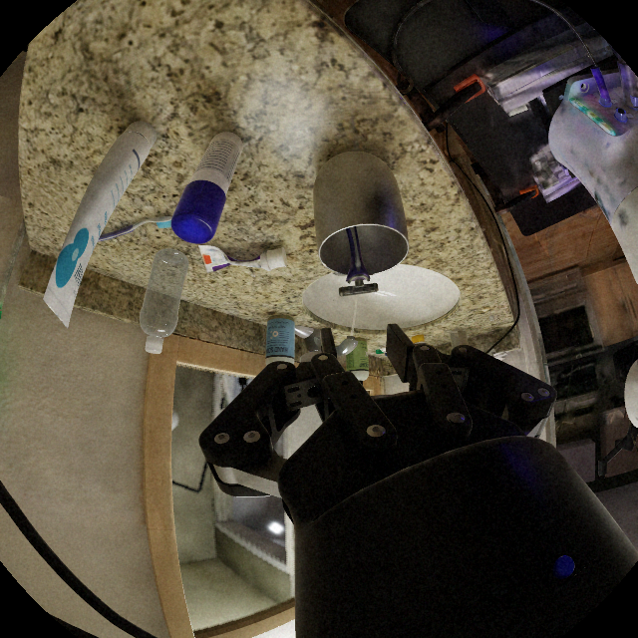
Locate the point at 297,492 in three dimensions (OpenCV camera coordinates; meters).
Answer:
(-0.006, 0.045, 0.061)

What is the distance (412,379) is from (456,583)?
0.116 m

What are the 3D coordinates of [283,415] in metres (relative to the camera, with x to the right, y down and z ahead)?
(-0.016, 0.045, 0.122)

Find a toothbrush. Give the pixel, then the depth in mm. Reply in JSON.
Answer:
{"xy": [165, 219], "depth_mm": 306}

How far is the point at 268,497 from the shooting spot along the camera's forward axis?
58.2 centimetres

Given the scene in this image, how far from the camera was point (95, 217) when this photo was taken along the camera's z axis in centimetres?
14.2

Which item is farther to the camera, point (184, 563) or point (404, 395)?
point (184, 563)

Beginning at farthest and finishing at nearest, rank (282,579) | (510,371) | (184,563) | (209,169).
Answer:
(282,579) > (184,563) > (209,169) > (510,371)

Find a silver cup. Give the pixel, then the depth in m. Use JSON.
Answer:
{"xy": [370, 197], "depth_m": 0.200}

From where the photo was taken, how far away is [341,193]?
8.14 inches

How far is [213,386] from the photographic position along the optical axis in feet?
1.886

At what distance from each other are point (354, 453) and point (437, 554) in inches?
1.95

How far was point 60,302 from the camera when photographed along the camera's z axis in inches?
4.88

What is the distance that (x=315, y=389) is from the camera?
123 millimetres

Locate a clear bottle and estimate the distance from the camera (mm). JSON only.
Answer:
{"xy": [161, 312], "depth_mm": 340}

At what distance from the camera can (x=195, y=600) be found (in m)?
0.338

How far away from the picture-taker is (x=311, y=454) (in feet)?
0.243

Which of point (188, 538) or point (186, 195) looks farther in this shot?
point (188, 538)

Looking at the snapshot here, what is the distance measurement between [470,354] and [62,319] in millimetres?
249

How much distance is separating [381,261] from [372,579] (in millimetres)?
259
